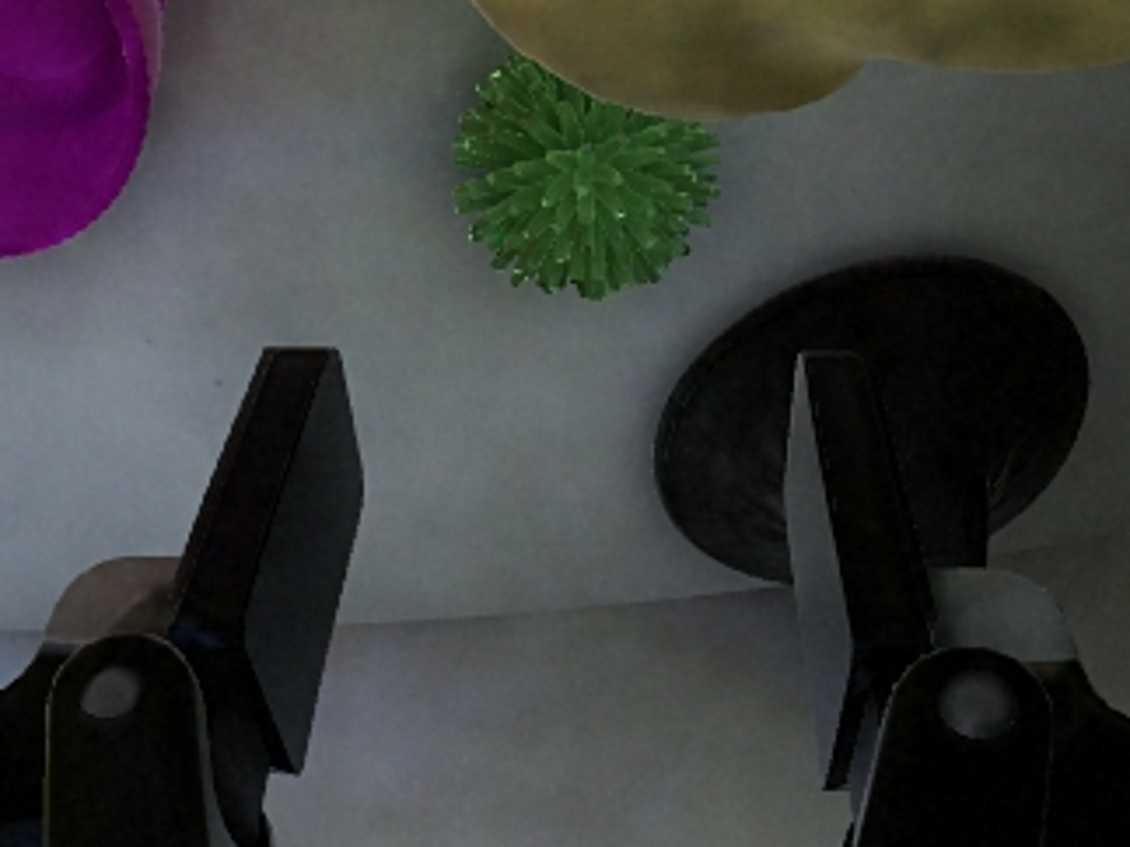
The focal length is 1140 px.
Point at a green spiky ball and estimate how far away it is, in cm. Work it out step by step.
Position in the image: (571, 208)
Edges: (455, 145), (684, 235)
Size in pixels = sqrt((684 - 455)^2 + (235 - 145)^2) = 246 px
True size: about 3.5 cm
Depth = focal length * true size / size in pixels = 1140 * 3.5 / 246 = 16.2 cm
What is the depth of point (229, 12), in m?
0.167
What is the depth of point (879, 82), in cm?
18.7
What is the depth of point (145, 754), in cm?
6.8
